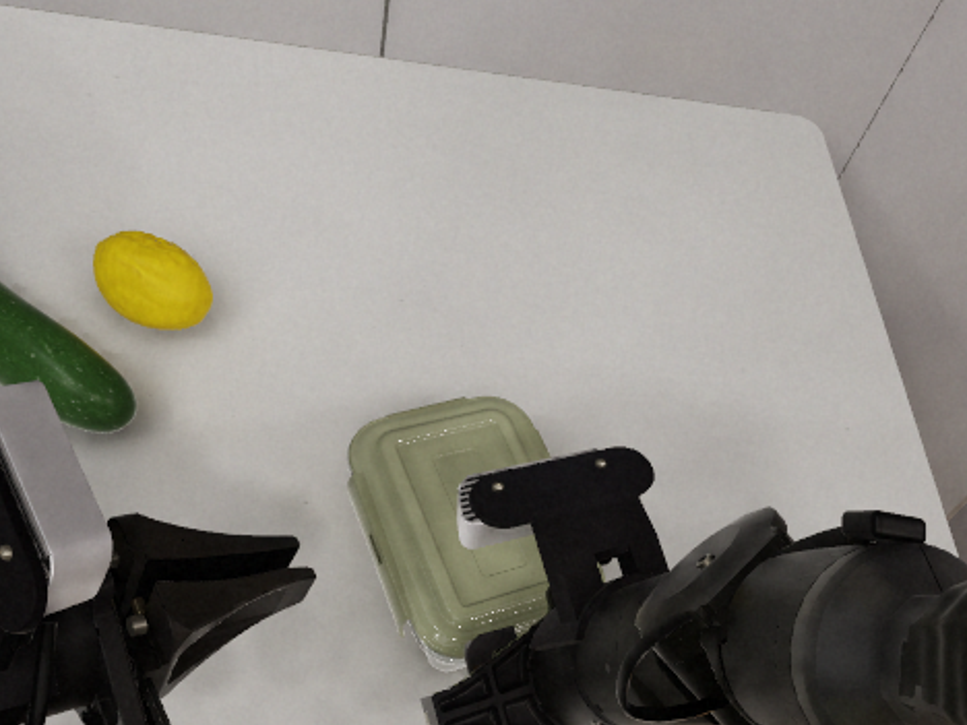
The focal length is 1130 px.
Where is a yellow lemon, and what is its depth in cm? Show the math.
Pixel: (160, 277)
Opposite edges: (134, 324), (167, 242)
Size in pixels = √((167 - 134)² + (324 - 242)²) = 88 px
Real size ≈ 5.0 cm
Distance = focal length × real size / size in pixels = 1130 × 5.0 / 88 = 64.2 cm
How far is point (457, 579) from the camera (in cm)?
54.9
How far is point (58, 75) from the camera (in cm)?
73.4
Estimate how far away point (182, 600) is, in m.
0.407
